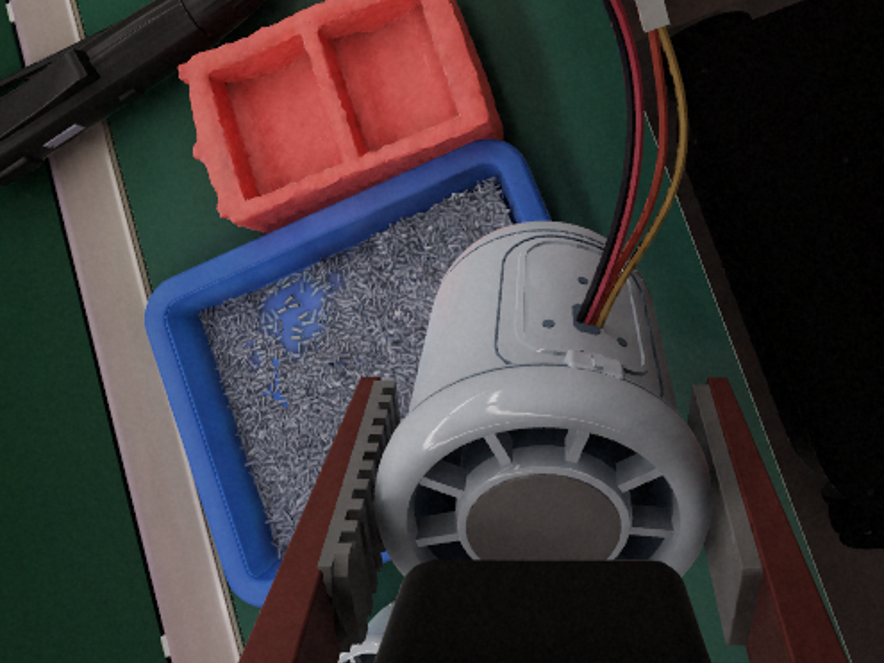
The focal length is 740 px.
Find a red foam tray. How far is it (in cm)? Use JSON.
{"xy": [311, 151], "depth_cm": 40.3}
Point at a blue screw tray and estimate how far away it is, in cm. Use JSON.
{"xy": [438, 179], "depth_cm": 37.8}
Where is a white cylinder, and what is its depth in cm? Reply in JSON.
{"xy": [590, 397], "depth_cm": 10.8}
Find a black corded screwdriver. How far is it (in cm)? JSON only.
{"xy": [99, 68], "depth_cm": 40.4}
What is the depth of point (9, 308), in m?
0.437
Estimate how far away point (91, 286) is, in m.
0.429
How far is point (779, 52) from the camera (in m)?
0.820
